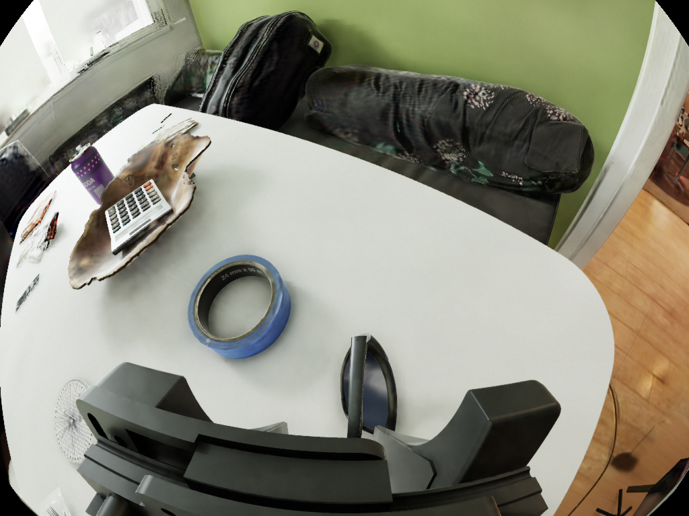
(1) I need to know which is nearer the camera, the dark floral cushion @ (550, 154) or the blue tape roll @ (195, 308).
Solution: blue tape roll
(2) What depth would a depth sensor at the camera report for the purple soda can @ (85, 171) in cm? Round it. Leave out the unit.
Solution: 34
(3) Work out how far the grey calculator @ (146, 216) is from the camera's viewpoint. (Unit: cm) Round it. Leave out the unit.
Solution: 30
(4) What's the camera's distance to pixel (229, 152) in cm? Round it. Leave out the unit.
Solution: 43
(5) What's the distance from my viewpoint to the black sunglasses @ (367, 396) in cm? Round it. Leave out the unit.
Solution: 19
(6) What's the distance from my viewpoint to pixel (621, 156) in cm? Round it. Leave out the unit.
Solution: 41
